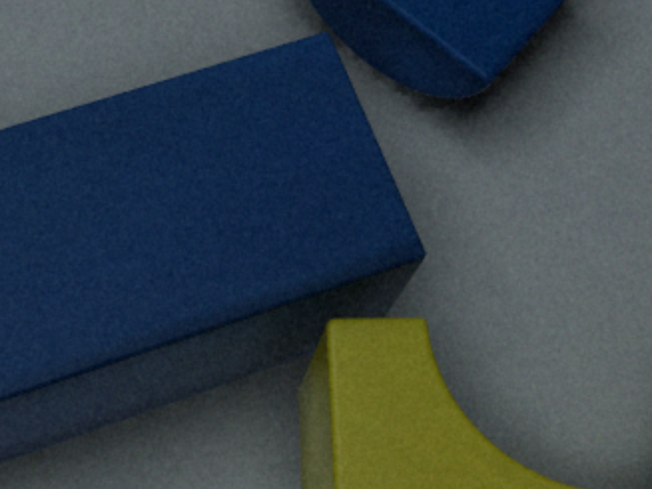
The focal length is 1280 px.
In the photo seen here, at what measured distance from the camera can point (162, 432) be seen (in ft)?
0.528

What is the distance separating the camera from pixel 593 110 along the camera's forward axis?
0.186m

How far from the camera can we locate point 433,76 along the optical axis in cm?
17.3

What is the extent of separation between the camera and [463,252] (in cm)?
17.6

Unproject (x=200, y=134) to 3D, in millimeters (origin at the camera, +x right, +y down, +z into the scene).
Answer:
(-14, -12, 142)

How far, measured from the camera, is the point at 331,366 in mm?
136

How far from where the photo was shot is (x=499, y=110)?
0.603 feet

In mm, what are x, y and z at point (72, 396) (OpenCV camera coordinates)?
(-28, 17, 138)

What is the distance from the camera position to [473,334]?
172mm

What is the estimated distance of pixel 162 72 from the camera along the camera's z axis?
0.178 m

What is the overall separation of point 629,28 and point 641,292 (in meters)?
0.041

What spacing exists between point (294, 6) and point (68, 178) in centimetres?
5.9

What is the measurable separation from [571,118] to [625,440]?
4.6 centimetres

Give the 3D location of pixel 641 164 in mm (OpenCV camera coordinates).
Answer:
(44, -11, 184)

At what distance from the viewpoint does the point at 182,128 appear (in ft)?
0.466

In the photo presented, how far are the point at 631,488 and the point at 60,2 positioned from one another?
0.335ft
